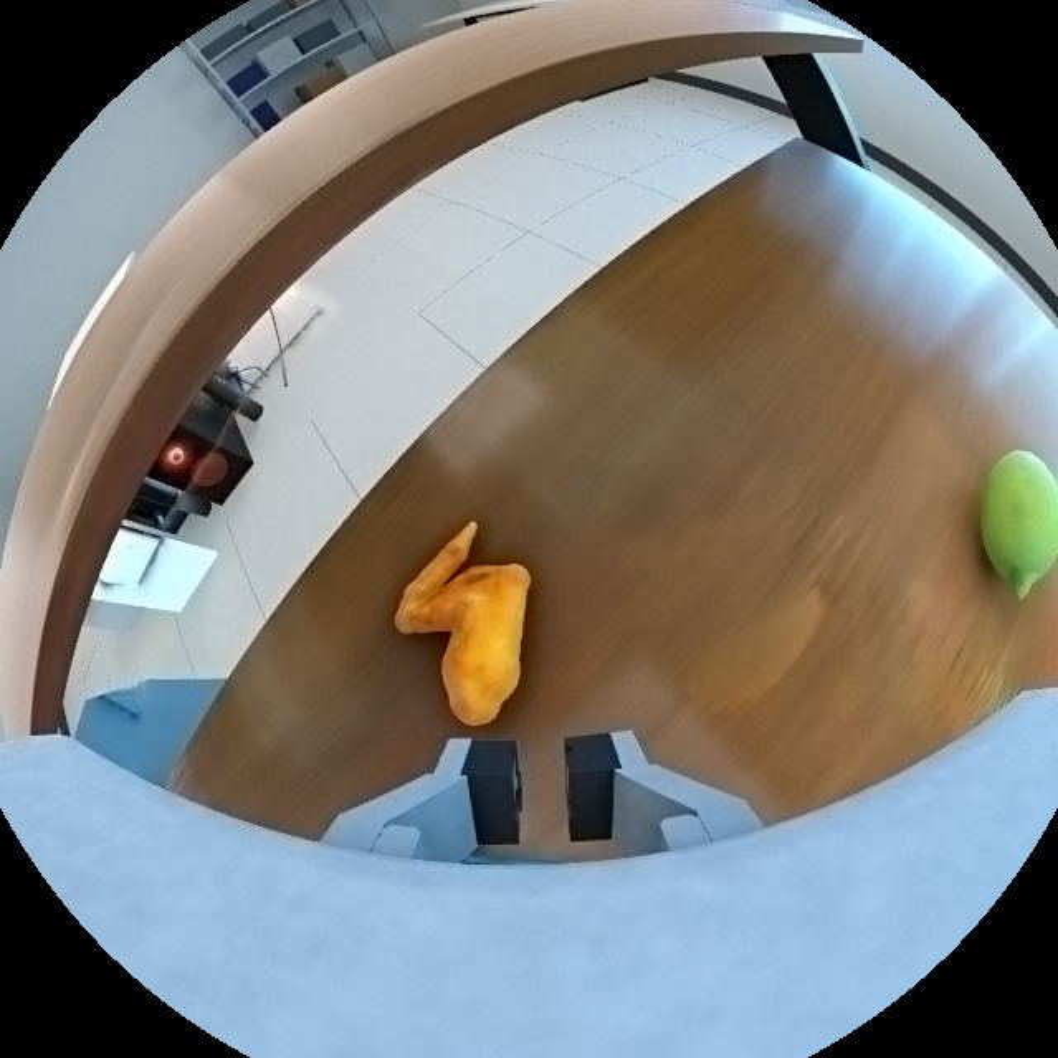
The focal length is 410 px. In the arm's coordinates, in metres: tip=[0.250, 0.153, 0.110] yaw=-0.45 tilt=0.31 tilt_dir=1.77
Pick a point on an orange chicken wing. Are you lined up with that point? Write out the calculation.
Orange chicken wing: pixel (483, 671)
Where the gripper would land: (575, 709)
Offset right in the picture: about -0.025 m
Offset up in the picture: about 0.018 m
Picture right, in the arm's axes = (cos(yaw), sin(yaw)) = (cos(-0.45), sin(-0.45)) = (0.900, -0.435)
Picture up, in the arm's axes = (-sin(yaw), cos(yaw)) = (0.435, 0.900)
Move = offset right * picture right + offset up * picture up = -0.025 * (0.900, -0.435) + 0.018 * (0.435, 0.900) = (-0.015, 0.027) m
New position = tip + move = (0.250, 0.153) + (-0.015, 0.027) = (0.235, 0.180) m
Length of the move = sqrt((-0.015)^2 + 0.027^2) = 0.031 m
Lined up (within 0.02 m)? 0.031 >= 0.02, so no
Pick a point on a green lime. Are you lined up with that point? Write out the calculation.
Green lime: pixel (996, 509)
Where the gripper would land: (575, 709)
Offset right in the picture: about 0.189 m
Offset up in the picture: about 0.050 m
Picture right, in the arm's axes = (cos(yaw), sin(yaw)) = (cos(-0.45), sin(-0.45)) = (0.900, -0.435)
Picture up, in the arm's axes = (-sin(yaw), cos(yaw)) = (0.435, 0.900)
Move = offset right * picture right + offset up * picture up = 0.189 * (0.900, -0.435) + 0.050 * (0.435, 0.900) = (0.192, -0.037) m
New position = tip + move = (0.250, 0.153) + (0.192, -0.037) = (0.442, 0.116) m
Length of the move = sqrt(0.192^2 + (-0.037)^2) = 0.196 m
Lined up (within 0.02 m)? 0.196 >= 0.02, so no
